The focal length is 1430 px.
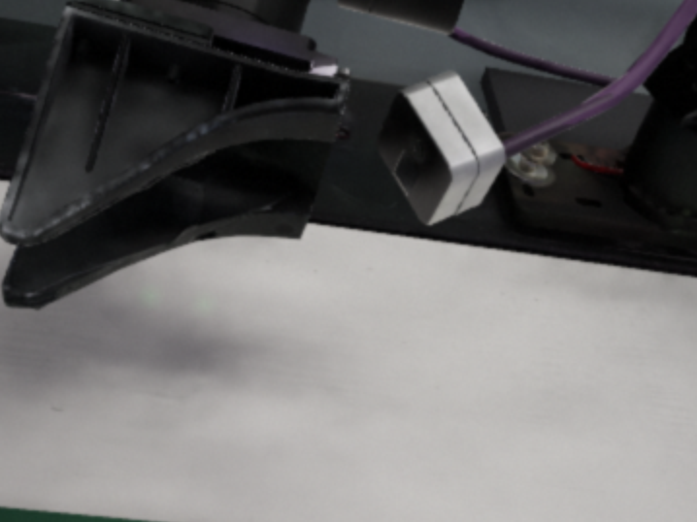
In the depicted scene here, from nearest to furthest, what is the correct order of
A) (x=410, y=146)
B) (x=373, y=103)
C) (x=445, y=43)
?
1. (x=410, y=146)
2. (x=373, y=103)
3. (x=445, y=43)

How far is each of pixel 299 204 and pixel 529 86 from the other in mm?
348

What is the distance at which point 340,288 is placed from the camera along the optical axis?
69.9 cm

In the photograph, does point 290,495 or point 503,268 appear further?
point 503,268

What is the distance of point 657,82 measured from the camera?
0.75 metres

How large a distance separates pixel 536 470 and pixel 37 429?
220 mm

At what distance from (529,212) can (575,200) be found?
36mm

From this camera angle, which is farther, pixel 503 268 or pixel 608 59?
pixel 608 59

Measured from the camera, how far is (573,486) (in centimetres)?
64.0

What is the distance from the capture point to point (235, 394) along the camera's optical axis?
2.056ft

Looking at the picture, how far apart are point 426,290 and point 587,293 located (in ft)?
0.30

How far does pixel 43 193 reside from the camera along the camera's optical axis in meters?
0.47

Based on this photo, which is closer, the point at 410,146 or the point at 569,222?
the point at 410,146

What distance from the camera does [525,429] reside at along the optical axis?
2.161 ft

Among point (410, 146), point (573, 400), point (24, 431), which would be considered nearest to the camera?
point (410, 146)

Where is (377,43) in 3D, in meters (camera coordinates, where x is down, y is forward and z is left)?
(-0.133, 0.877, -0.018)

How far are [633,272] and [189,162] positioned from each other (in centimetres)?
35.4

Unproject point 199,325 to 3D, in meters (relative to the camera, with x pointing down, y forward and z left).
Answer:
(0.029, 0.654, 0.068)

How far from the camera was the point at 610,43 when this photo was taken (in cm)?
95.6

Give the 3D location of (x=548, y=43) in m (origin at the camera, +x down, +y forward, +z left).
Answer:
(-0.142, 0.934, -0.131)

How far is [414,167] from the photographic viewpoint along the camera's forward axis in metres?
0.55

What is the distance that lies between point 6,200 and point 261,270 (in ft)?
0.79

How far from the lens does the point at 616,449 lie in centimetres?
66.5
